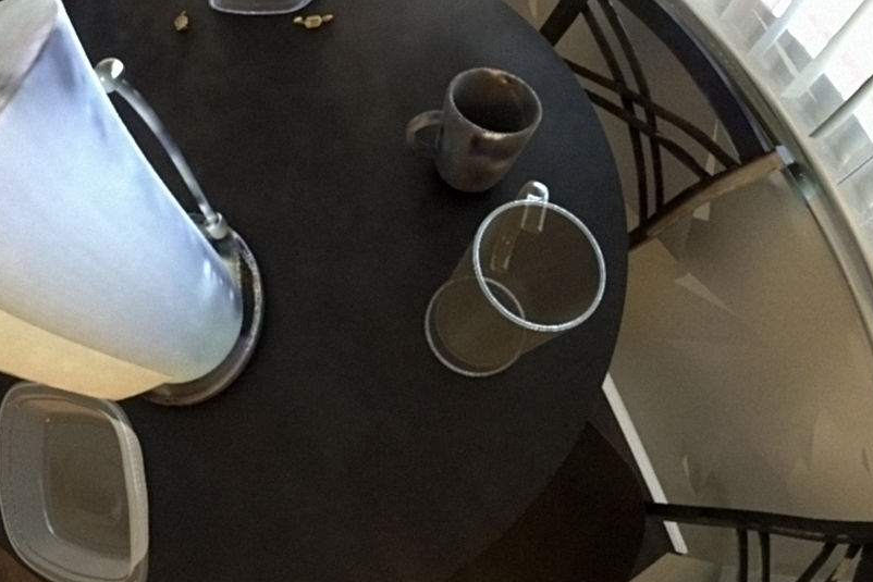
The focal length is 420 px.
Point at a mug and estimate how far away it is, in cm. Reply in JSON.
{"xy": [501, 119], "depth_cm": 42.8}
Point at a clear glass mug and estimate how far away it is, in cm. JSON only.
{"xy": [519, 261], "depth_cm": 33.9}
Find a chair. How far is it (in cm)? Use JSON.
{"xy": [681, 206], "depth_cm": 56.4}
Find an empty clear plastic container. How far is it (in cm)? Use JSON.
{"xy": [80, 493], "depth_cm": 21.4}
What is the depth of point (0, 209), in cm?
7.3
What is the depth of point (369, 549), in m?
0.28
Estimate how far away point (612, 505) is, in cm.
59.2
